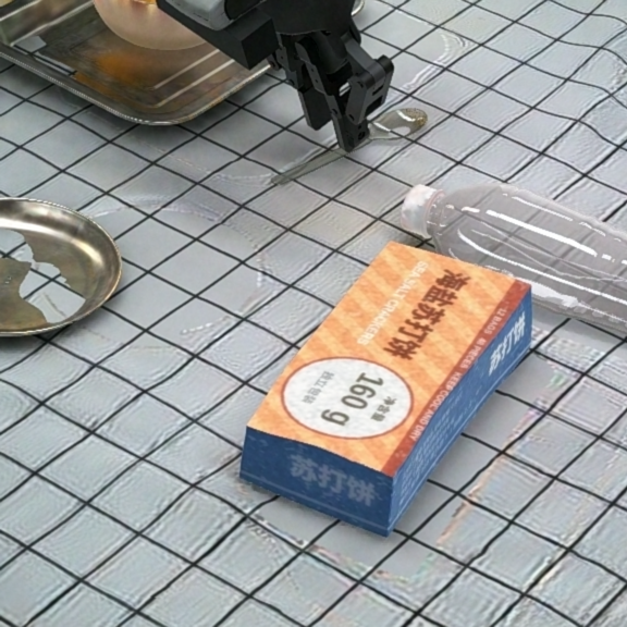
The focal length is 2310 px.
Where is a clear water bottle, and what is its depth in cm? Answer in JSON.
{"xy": [507, 225], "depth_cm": 143.2}
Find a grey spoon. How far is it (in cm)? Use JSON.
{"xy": [417, 119], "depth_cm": 160.9}
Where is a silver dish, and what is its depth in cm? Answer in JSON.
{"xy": [95, 253], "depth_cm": 144.8}
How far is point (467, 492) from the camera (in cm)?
130.7
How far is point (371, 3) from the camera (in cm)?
173.9
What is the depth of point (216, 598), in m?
1.222
